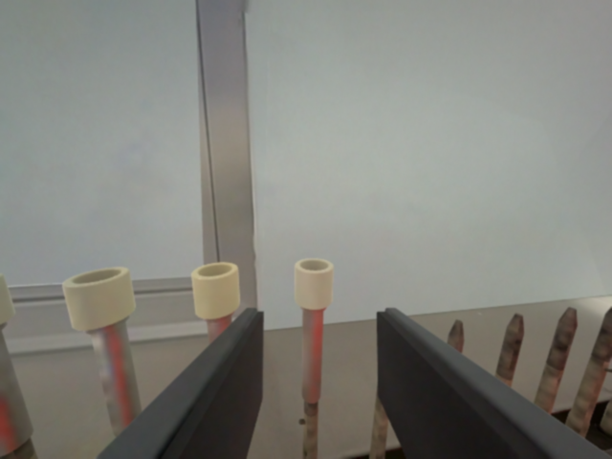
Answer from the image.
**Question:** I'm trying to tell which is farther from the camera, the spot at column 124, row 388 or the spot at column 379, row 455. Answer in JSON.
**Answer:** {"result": "spot at column 379, row 455"}

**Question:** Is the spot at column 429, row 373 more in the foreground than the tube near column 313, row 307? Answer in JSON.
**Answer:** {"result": true}

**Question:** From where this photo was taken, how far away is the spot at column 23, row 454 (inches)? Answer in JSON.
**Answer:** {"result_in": 3.9}

